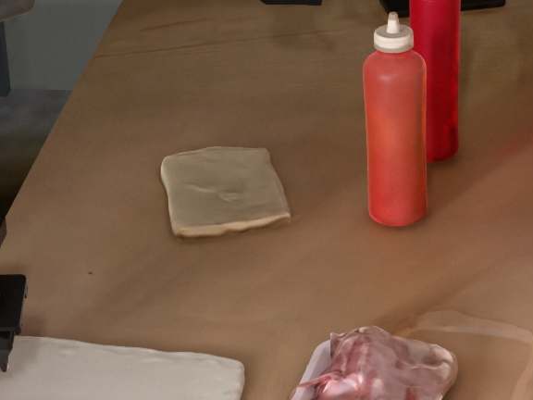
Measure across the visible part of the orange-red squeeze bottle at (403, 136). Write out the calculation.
Actual size ≈ 6.5 cm
Edges: (366, 137), (425, 136)
Size in pixels = √((425 − 366)² + (137 − 136)²) = 59 px
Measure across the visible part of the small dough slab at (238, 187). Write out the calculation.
Actual size ≈ 13.4 cm
Edges: (168, 200), (280, 180)
Size in pixels = √((280 − 168)² + (200 − 180)²) = 114 px
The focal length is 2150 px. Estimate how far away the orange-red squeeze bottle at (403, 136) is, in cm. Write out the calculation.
Depth = focal length × actual size ÷ size in pixels = 2150 × 6.5 ÷ 59 = 236.9 cm
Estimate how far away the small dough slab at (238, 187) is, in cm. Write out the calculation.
Depth = focal length × actual size ÷ size in pixels = 2150 × 13.4 ÷ 114 = 252.7 cm
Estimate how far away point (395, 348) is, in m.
2.136
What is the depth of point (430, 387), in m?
2.084
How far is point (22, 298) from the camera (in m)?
2.039
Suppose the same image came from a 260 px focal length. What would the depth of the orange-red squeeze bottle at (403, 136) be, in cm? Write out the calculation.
Depth = focal length × actual size ÷ size in pixels = 260 × 6.5 ÷ 59 = 28.6 cm
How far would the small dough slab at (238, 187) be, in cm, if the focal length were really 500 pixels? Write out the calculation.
Depth = focal length × actual size ÷ size in pixels = 500 × 13.4 ÷ 114 = 58.8 cm
